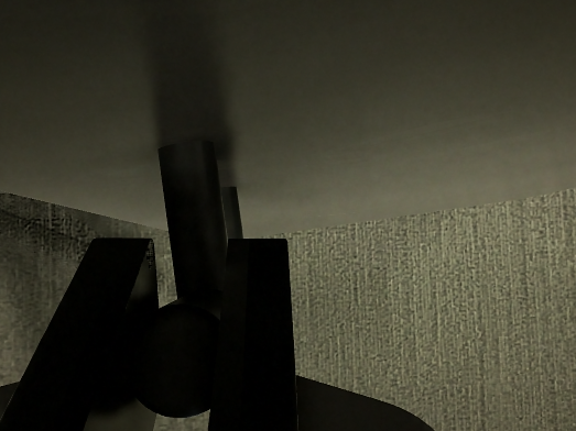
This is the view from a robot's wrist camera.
Q1. Which is the more faraway one, point x=282, y=47 or point x=536, y=128?
A1. point x=536, y=128

Q2. For point x=98, y=283 and point x=406, y=334, which is farther from the camera?
A2. point x=406, y=334

Q3. Say whether point x=297, y=45 sits closer to the lens than point x=257, y=108 does. Return a boolean.
A3. true

Q4. Find the distance between point x=297, y=45 and point x=536, y=128.
A4. roughly 0.106 meters

Q5. distance point x=17, y=92 and point x=406, y=334
A5. roughly 0.768 meters

